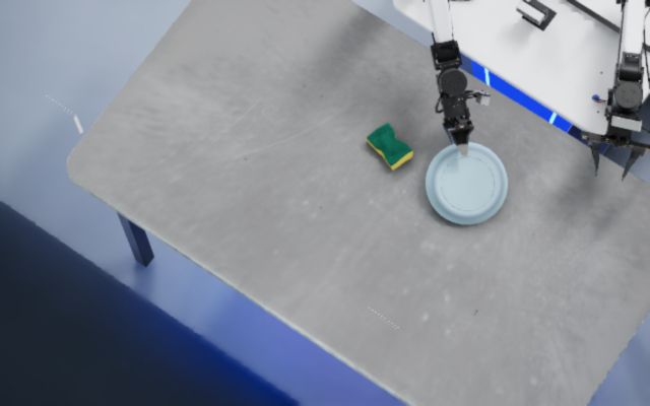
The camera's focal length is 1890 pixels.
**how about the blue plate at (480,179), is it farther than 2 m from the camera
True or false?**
true

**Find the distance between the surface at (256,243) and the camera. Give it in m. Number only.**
4.52

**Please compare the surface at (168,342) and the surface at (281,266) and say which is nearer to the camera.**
surface at (281,266)

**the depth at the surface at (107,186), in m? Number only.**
4.58

